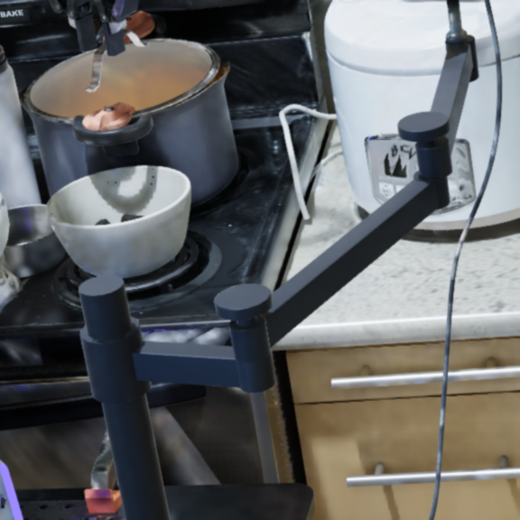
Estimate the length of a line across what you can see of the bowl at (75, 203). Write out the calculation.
Physical size: about 14.5 cm
Opposite edges: (49, 222), (187, 222)
Apparent size = 187 - 49 = 138 px
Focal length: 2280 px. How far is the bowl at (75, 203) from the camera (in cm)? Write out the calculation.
Depth = focal length * physical size / apparent size = 2280 * 14.5 / 138 = 239.6 cm
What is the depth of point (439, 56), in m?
2.391
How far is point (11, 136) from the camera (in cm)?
254.3
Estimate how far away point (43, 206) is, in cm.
256.3
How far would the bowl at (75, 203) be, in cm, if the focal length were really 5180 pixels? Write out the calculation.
Depth = focal length * physical size / apparent size = 5180 * 14.5 / 138 = 544.3 cm
